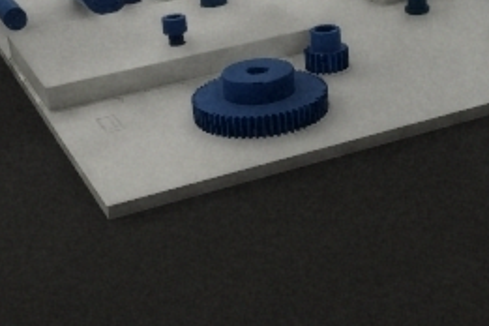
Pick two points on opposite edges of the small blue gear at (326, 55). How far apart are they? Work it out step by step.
Physical span ≈ 2.7 cm
Opposite edges: (326, 24), (326, 74)
Apparent span = 74 − 24 = 50 px
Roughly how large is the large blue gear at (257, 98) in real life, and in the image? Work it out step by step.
Physical span ≈ 6.2 cm
Opposite edges: (191, 98), (327, 98)
Apparent span = 327 − 191 = 136 px
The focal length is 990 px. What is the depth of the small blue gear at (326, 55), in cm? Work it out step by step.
Depth = focal length × physical span / apparent span = 990 × 2.7 / 50 = 53.5 cm
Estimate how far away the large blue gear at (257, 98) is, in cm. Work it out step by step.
Depth = focal length × physical span / apparent span = 990 × 6.2 / 136 = 45.1 cm
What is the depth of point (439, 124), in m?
0.434
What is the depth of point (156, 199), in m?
0.389
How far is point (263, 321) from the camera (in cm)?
31.1
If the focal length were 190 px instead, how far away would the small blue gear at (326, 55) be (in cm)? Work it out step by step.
Depth = focal length × physical span / apparent span = 190 × 2.7 / 50 = 10.3 cm
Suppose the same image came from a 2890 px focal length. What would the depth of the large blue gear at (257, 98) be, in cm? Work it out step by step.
Depth = focal length × physical span / apparent span = 2890 × 6.2 / 136 = 131.8 cm
